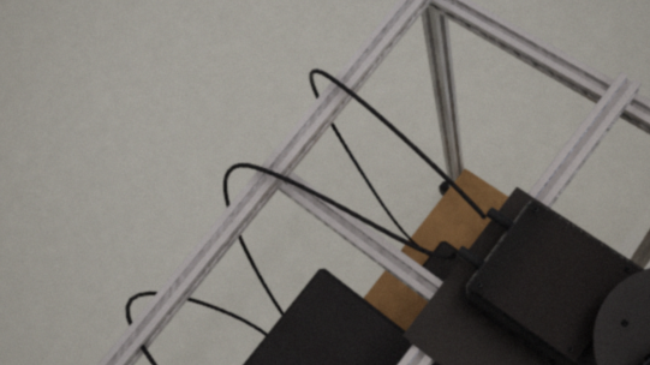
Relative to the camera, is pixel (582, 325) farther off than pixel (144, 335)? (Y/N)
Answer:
N
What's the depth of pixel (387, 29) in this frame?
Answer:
That's 30.4 inches.
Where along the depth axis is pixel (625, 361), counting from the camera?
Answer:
Its depth is about 21.6 inches.
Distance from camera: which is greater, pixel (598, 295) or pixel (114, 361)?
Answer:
Pixel (114, 361) is deeper.
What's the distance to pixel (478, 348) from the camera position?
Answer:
Maybe 25.5 inches.
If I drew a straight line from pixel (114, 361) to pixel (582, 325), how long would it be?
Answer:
Close to 15.8 inches.
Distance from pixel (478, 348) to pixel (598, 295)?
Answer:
roughly 4.2 inches
